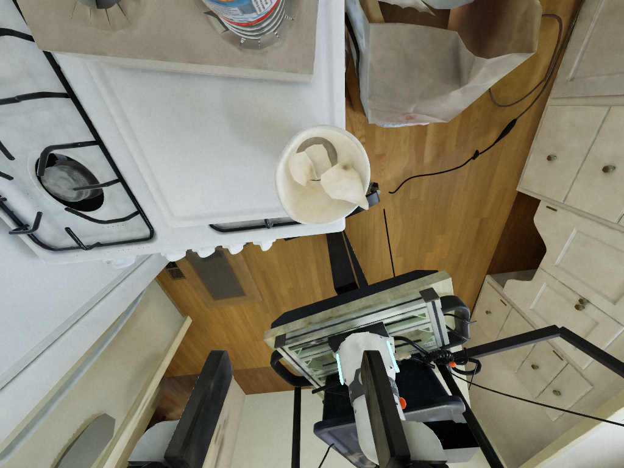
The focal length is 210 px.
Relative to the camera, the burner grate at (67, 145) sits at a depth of 28.1 centimeters.
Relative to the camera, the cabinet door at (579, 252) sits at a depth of 104.0 centimeters.
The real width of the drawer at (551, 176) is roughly 25.7 centimeters.
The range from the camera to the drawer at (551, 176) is 110.3 centimeters.
